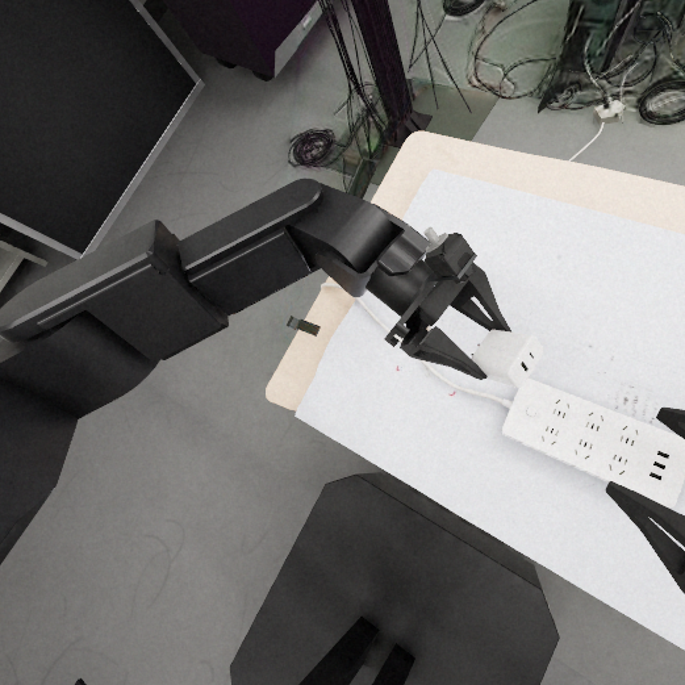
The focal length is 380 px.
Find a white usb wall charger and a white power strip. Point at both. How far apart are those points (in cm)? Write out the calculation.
White usb wall charger: at (500, 363), depth ≈ 34.4 cm
White power strip: at (566, 429), depth ≈ 49.8 cm
Difference in the image plane ≈ 15.8 cm
Depth difference = 49.8 - 34.4 = 15.4 cm
Total distance = sqrt(difference in the image plane^2 + depth difference^2) = sqrt(15.8^2 + 15.4^2) = 22.1 cm
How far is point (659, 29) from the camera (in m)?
1.357
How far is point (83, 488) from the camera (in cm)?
147.6
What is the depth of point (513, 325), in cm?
58.1
